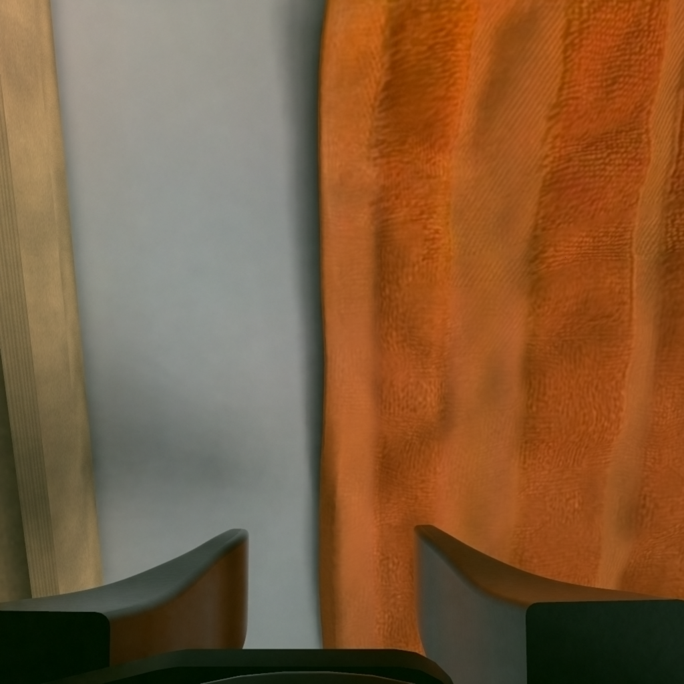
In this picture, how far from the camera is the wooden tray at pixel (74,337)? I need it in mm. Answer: roughly 145 mm
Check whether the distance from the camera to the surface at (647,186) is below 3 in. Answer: no
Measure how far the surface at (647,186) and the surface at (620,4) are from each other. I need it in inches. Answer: roughly 1.9 in
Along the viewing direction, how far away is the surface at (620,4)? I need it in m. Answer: roughly 0.121 m
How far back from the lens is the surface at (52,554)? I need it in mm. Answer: roughly 136 mm
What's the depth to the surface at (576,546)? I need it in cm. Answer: roughly 16.0 cm
